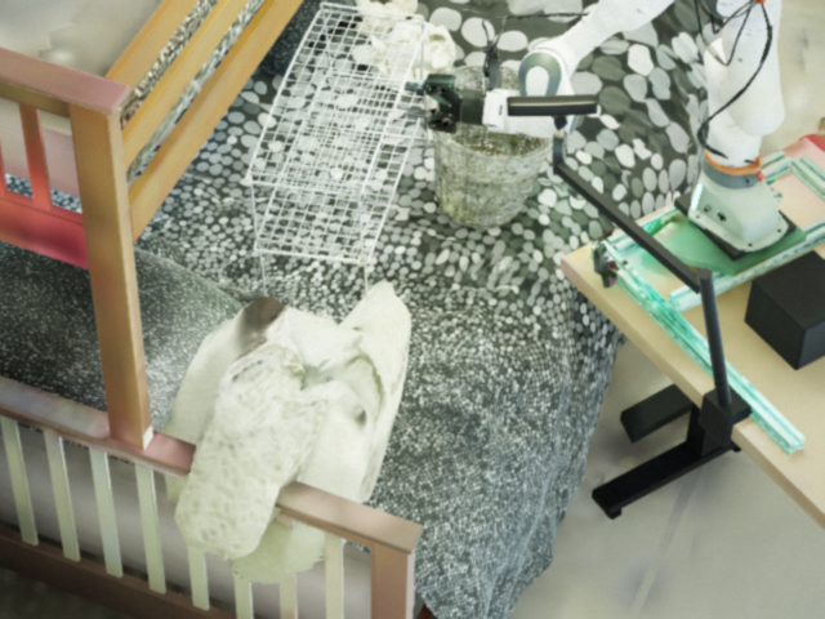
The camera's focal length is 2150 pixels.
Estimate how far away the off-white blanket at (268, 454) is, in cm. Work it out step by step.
Physical size ~ 54.2 cm
Opposite edges: (234, 574), (310, 313)
Size in the image = sqrt((310 - 234)**2 + (574 - 313)**2) = 272 px
Depth = focal length * physical size / size in the image = 2150 * 54.2 / 272 = 428.4 cm
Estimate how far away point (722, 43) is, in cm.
434.2
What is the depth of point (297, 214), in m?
4.682
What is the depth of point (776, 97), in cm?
434.1
